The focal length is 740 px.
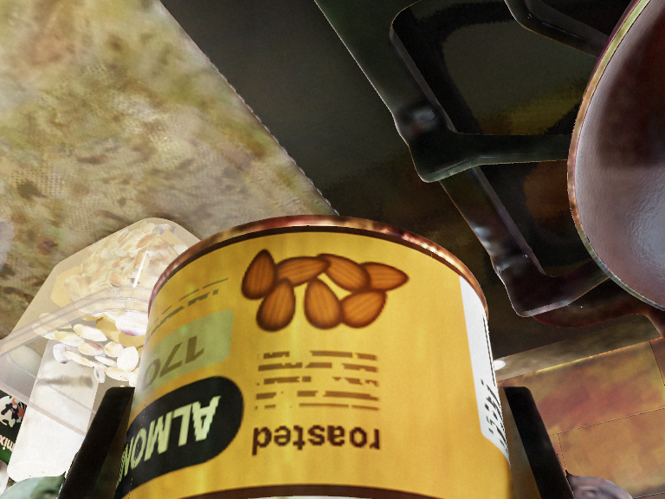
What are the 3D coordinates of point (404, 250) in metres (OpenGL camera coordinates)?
(0.015, 0.000, -0.154)

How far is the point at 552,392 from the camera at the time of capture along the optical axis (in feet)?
1.58

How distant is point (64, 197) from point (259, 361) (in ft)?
0.92

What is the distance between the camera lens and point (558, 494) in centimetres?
13.5

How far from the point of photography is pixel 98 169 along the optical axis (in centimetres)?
36.5

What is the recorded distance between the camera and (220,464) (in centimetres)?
12.3

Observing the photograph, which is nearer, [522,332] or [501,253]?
[501,253]

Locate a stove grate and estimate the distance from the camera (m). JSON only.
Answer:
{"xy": [370, 25], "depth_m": 0.266}

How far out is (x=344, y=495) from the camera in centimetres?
11.7

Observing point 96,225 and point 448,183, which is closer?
point 448,183

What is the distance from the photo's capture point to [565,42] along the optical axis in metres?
0.24

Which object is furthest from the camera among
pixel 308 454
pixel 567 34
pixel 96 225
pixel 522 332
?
pixel 522 332

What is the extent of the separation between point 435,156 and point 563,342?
23.2cm

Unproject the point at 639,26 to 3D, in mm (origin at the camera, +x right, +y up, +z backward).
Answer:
(91, 66, -219)

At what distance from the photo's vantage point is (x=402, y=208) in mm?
375

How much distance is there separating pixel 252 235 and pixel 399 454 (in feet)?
0.18

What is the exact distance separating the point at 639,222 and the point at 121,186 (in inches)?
9.53

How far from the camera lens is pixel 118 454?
0.15 meters
